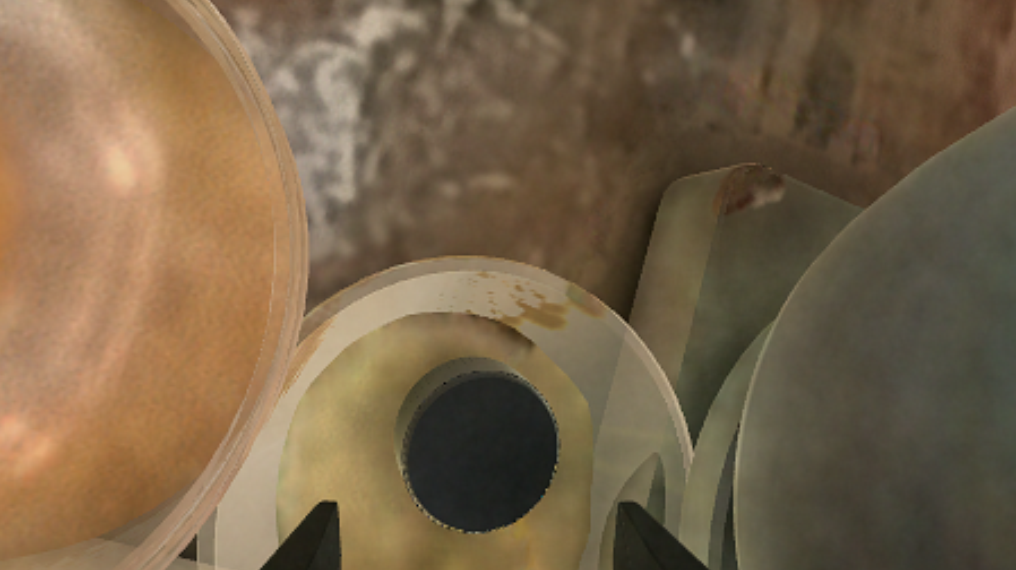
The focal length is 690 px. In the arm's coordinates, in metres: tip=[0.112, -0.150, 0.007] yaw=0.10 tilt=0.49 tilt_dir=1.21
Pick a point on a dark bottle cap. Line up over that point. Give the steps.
Dark bottle cap: pixel (462, 482)
Spot straight below the gripper: (425, 459)
Offset right in the picture ≈ 0.010 m
Offset up in the picture ≈ -0.005 m
Picture right, in the arm's axes = (cos(yaw), sin(yaw)) = (cos(0.10), sin(0.10)) = (0.995, 0.100)
Picture up, in the arm's axes = (-sin(yaw), cos(yaw)) = (-0.100, 0.995)
Move = offset right * picture right + offset up * picture up = 0.010 * (0.995, 0.100) + (-0.005) * (-0.100, 0.995) = (0.010, -0.004) m
Goal = tip + move = (0.112, -0.150) + (0.010, -0.004) = (0.122, -0.154) m
Distance to move = sqrt(0.010^2 + (-0.004)^2) = 0.011 m
Lined up before moving (within 0.02 m)? 0.011 < 0.02, so yes
